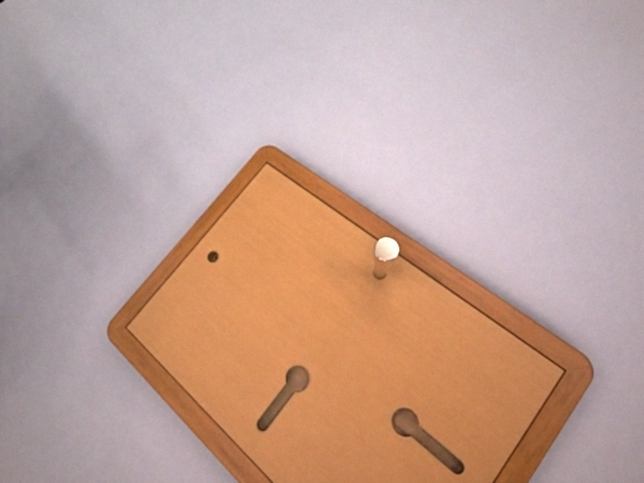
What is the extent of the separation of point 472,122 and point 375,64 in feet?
0.220

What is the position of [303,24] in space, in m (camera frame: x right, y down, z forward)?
(-0.012, -0.140, 0.214)

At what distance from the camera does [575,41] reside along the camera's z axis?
18.2cm

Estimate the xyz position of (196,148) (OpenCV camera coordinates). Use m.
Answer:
(-0.076, -0.057, 0.200)

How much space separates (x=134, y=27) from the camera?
23.5cm

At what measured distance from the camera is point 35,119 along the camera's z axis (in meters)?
0.226

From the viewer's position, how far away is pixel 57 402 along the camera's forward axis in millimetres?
171

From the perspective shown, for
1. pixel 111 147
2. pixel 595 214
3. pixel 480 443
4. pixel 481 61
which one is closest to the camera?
pixel 480 443

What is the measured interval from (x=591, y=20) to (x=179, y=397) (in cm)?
28.7

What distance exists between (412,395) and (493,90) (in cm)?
16.3

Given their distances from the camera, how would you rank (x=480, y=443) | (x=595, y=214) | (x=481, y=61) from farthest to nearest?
(x=481, y=61)
(x=595, y=214)
(x=480, y=443)

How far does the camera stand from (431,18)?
7.89 inches

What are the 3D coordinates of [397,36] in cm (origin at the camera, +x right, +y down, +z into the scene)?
(4.6, -12.4, 20.0)

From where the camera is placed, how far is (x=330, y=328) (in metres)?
0.140

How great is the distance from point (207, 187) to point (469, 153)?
14.6 centimetres

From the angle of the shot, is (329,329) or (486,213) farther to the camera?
(486,213)

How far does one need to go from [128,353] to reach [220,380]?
0.152 feet

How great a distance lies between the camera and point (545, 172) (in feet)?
0.544

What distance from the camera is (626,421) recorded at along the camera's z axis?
0.440 feet

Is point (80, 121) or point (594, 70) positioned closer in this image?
point (594, 70)

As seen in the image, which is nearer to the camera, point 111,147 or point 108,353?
point 108,353

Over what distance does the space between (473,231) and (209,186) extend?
0.477 ft

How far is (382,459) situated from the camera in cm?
12.5
